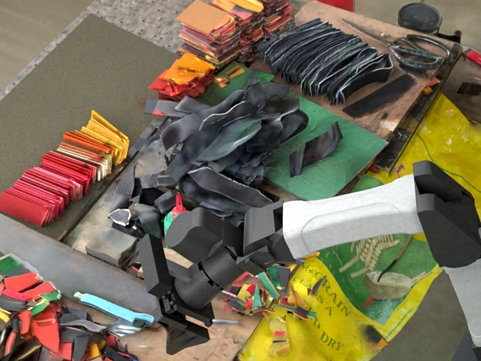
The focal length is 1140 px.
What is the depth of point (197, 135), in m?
2.04
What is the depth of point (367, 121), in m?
2.15
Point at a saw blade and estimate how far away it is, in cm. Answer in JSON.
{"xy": [125, 286], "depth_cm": 187.4}
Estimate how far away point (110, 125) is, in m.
2.13
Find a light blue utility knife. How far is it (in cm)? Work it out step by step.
Location: (87, 298)
Edge pixels: (73, 296), (152, 323)
Span in pixels = √((152 - 73)² + (323 - 296)²) = 83 px
Real span ≈ 13.8 cm
Depth = focal length · real span / span in pixels = 1140 · 13.8 / 83 = 189.5 cm
